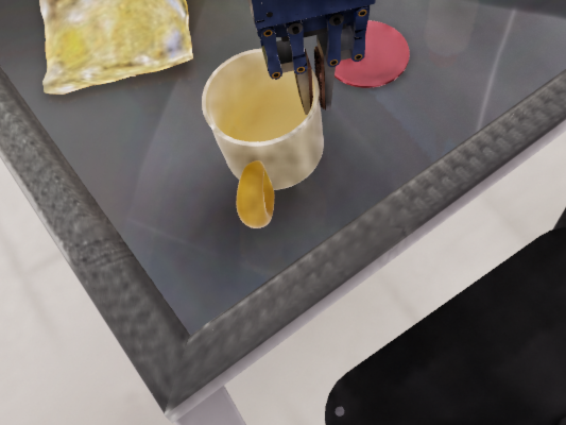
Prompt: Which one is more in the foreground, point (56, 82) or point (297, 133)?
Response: Pretty sure it's point (297, 133).

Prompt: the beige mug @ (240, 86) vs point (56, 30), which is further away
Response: Looks like point (56, 30).

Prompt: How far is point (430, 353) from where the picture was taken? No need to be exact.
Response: Approximately 92 centimetres.

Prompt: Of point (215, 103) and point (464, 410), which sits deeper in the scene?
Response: Point (464, 410) is the more distant one.

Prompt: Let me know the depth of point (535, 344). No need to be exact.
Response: 92 centimetres, roughly.

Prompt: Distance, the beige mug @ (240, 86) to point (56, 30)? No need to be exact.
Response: Approximately 28 centimetres.

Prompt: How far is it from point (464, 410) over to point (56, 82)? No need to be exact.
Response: 63 centimetres

